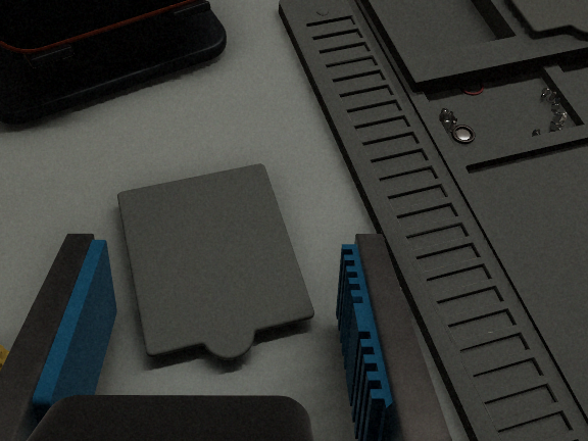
- Please identify which of the surface at (375, 370) and the surface at (195, 261) is nearest the camera.
A) the surface at (195, 261)
B) the surface at (375, 370)
- B
- Please identify which of the surface at (243, 128) and the surface at (486, 308) is nearest the camera.
A) the surface at (486, 308)
B) the surface at (243, 128)
- A
- does the camera sit more than 9 centimeters from the surface at (86, 23)
A) No
B) Yes
- B
- In this picture, how far from the camera is the compartment lid at (214, 224)?
A) 10.1 centimeters
B) 16.7 centimeters
C) 45.0 centimeters
D) 27.4 centimeters
- B
- How far off is the surface at (233, 170) from whoever took this picture?
A) 17.6 centimeters
B) 51.3 centimeters
C) 30.1 centimeters
- A
- How far from the camera would you say the surface at (236, 182) is?
A) 2.2 centimeters
B) 4.4 centimeters
C) 17.4 centimeters
D) 8.7 centimeters
- C
- what is distance between the compartment lid at (214, 224) and the surface at (486, 308)
A) 7.0 centimeters
B) 10.1 centimeters
C) 4.9 centimeters
D) 3.4 centimeters
- A
- How distant is the surface at (243, 128) from the surface at (86, 23)?
A) 8.6 centimeters
B) 3.2 centimeters
C) 14.2 centimeters
D) 5.2 centimeters
- D
